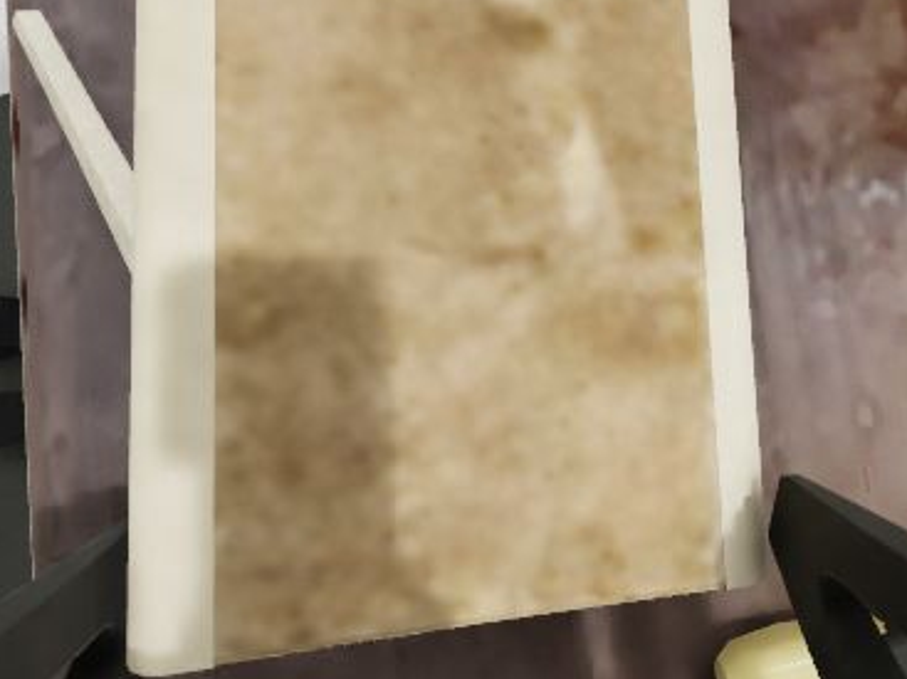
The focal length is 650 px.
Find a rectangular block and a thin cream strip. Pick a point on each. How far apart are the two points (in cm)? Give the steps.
Rectangular block: pixel (418, 332), depth ≈ 9.5 cm
Thin cream strip: pixel (117, 196), depth ≈ 16.0 cm
Difference across the image ≈ 8.6 cm
Depth difference = 16.0 − 9.5 = 6.5 cm
Distance = √(difference across the image² + depth difference²) = √(8.6² + 6.5²) = 10.8 cm
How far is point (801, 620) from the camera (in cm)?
10.0
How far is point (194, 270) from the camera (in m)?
0.088
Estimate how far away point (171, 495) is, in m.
0.085
